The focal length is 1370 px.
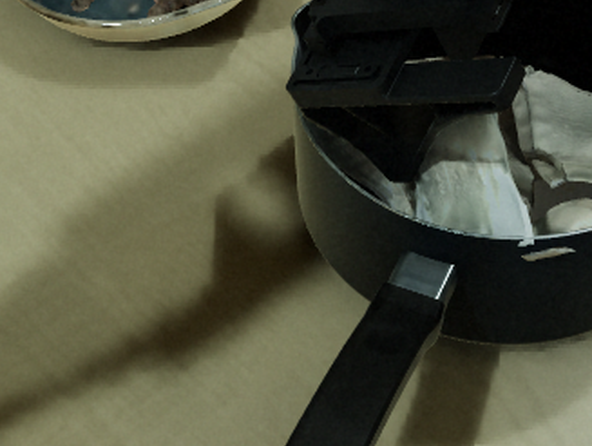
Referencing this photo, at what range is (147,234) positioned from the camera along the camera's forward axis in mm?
708

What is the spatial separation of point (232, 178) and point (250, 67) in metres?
0.082

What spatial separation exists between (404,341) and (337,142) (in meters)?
0.139

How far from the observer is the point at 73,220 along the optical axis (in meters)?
0.716

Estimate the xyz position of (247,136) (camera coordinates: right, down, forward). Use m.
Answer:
(-0.027, -0.047, 0.746)

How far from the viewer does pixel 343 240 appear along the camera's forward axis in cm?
64.6

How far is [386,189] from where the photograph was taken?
0.679 m

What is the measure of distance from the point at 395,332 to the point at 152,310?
0.504ft

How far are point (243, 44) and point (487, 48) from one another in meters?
0.140

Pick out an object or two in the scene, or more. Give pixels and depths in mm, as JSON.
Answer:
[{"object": "black pot", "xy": [390, 256], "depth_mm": 622}]

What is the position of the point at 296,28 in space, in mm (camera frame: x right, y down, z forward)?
(0, -96, 673)

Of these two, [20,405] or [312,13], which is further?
[20,405]

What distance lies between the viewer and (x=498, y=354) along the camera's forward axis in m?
0.655

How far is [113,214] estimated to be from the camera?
0.717 m

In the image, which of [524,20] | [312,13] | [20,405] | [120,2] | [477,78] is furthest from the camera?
[120,2]

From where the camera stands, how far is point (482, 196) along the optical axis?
598 millimetres

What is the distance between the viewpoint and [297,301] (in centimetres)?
67.8

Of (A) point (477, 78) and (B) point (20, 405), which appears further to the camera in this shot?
(B) point (20, 405)
